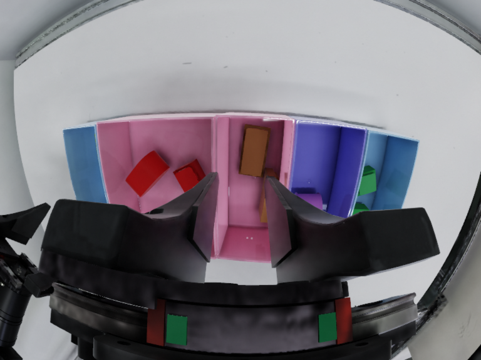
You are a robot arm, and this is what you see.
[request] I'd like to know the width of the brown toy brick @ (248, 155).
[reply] 31 mm
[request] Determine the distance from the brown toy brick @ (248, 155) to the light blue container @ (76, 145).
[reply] roughly 255 mm
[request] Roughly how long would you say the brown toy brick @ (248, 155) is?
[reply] Best guess, 62 mm.
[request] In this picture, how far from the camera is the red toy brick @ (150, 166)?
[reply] The camera is 243 mm from the red toy brick @ (150, 166).
